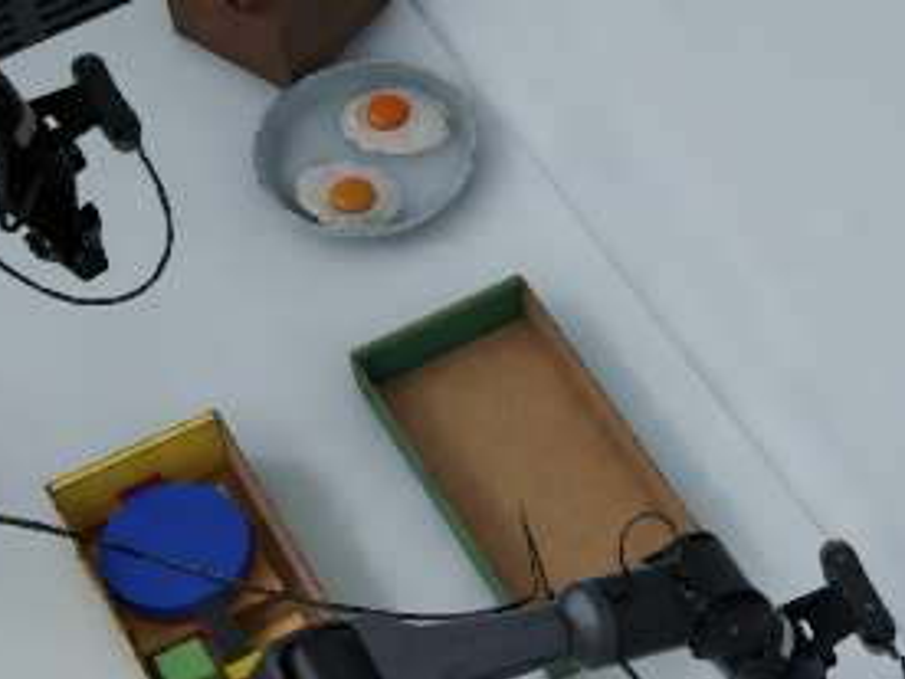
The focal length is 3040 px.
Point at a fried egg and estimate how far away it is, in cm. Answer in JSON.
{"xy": [372, 195], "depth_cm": 242.7}
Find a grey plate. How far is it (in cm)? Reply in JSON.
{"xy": [286, 132], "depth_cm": 248.1}
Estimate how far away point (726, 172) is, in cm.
205.7
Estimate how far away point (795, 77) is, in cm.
185.7
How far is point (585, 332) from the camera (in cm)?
237.0
